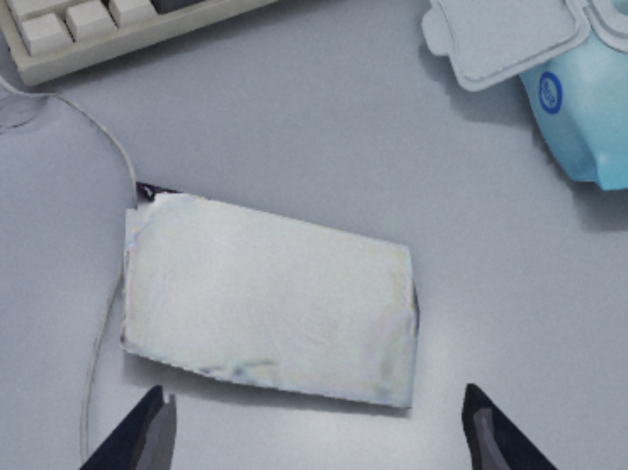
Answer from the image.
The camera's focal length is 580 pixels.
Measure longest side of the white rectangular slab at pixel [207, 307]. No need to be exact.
4in
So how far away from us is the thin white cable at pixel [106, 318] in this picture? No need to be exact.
9in
